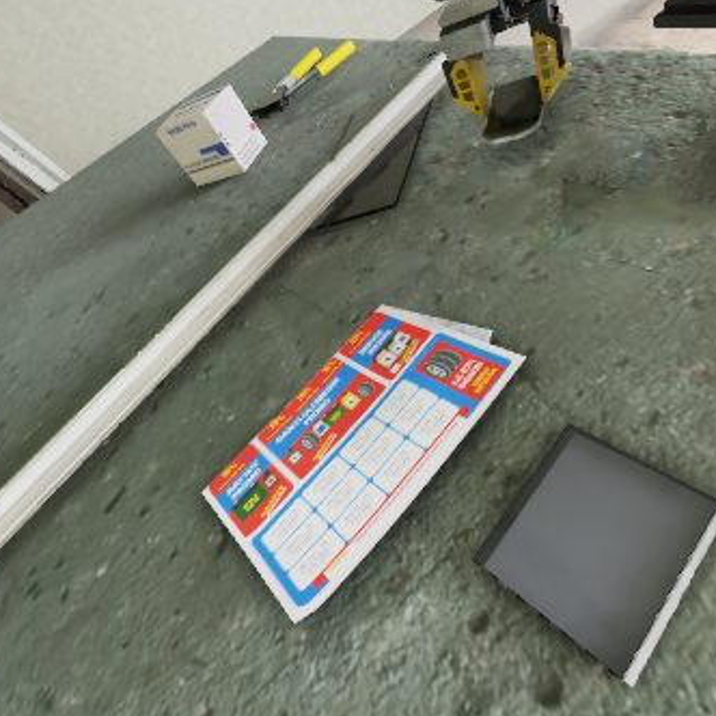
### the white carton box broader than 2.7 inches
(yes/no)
yes

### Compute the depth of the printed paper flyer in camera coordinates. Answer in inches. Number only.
14

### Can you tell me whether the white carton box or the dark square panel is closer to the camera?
dark square panel

